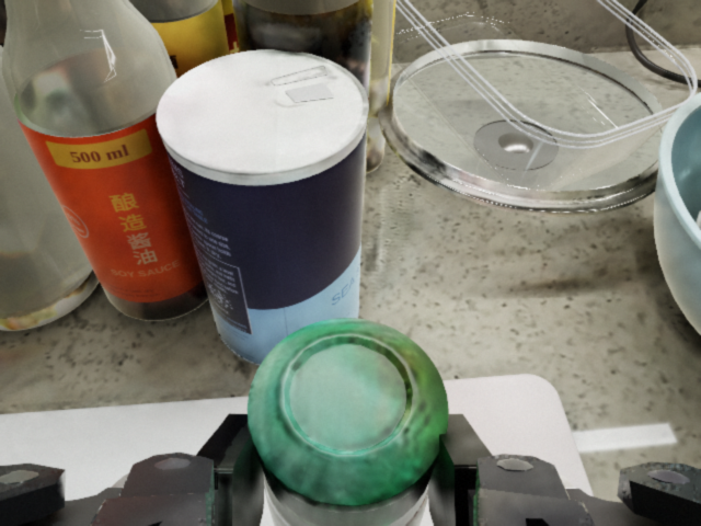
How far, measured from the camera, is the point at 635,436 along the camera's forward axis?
11.57 inches

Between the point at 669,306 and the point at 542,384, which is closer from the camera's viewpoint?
the point at 542,384

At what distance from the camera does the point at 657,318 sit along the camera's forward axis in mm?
342

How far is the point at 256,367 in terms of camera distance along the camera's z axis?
31.7 cm

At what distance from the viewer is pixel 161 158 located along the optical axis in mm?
258

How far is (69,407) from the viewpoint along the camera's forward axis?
30.0 centimetres

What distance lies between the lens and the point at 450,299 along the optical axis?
1.144 feet

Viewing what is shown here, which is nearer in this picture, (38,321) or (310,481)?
(310,481)

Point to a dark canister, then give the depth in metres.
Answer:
(286, 144), 0.222 metres

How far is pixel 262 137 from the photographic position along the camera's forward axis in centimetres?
22.5

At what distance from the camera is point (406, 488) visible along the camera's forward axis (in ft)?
0.341

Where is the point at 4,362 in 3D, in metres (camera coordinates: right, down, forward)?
(-0.189, 0.054, 0.317)

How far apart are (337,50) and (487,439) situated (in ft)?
0.653

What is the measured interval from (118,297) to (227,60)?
0.144 meters

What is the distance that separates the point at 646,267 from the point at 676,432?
0.112 m

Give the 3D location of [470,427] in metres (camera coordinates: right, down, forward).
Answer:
(0.024, 0.033, 0.115)

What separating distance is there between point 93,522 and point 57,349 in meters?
0.302
